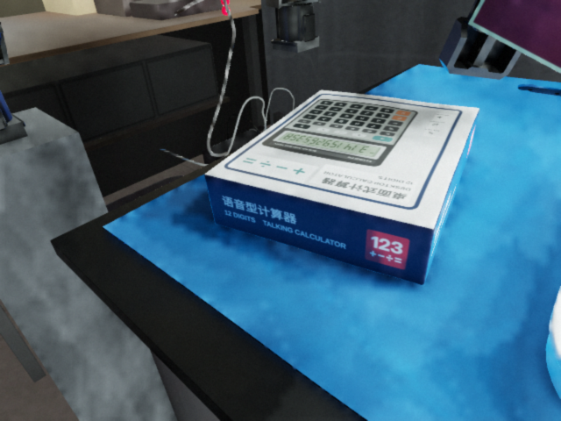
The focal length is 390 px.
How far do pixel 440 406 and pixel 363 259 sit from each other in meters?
0.08

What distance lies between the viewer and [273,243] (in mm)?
244

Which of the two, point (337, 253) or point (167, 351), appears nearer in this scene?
point (167, 351)

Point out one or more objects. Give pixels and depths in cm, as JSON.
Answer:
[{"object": "calculator box", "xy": [327, 181], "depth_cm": 22.7}]

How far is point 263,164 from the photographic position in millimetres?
249

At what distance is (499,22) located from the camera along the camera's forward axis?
19.9cm

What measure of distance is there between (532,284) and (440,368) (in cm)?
7.8

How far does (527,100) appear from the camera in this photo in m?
0.42

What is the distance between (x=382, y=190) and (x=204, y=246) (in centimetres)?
11.3

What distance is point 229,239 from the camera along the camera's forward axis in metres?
0.25

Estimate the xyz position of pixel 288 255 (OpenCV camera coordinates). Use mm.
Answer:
(5, 27, 234)

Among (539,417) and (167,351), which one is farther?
(167,351)

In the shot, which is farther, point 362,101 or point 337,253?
point 362,101

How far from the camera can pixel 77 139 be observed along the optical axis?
0.43 meters

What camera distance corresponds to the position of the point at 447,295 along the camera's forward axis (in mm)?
201

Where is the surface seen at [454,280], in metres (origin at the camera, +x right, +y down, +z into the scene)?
(0.092, 0.037, 0.209)

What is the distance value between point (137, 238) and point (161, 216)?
0.086ft

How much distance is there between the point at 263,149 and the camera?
26.7 centimetres
